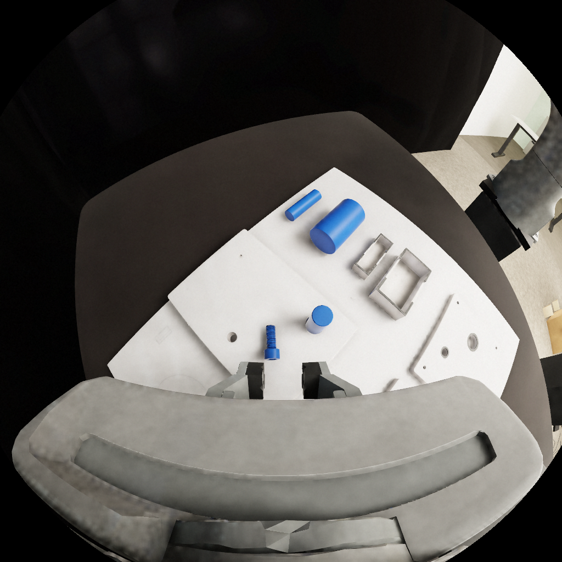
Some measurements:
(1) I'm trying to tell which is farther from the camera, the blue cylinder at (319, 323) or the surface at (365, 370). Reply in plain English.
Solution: The surface at (365, 370) sits farther back.
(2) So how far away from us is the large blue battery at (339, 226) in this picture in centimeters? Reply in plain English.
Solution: Estimated at 20.8 centimeters.
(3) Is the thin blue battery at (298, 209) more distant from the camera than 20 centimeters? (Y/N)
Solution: Y
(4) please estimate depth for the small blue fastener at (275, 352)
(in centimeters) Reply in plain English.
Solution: Looks like 17.0 centimeters.
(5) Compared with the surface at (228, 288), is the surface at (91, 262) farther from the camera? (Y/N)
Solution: Y
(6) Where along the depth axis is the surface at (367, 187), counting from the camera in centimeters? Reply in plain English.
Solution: Approximately 28.0 centimeters.
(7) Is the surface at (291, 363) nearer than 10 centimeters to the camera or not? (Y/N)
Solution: N
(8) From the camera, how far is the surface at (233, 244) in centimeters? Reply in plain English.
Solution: Close to 22.1 centimeters.
